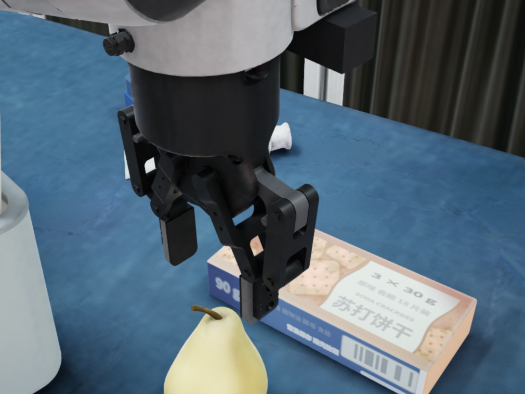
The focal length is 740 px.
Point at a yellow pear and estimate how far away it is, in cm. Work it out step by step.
Pixel: (204, 371)
Edge pixels: (174, 360), (262, 360)
Apparent size = 262 - 174 = 88 px
Physical size ≈ 6.1 cm
Depth = focal length × physical size / apparent size = 740 × 6.1 / 88 = 51.3 cm
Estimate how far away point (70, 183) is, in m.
0.77
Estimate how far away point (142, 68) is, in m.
0.33
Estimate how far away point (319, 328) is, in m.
0.57
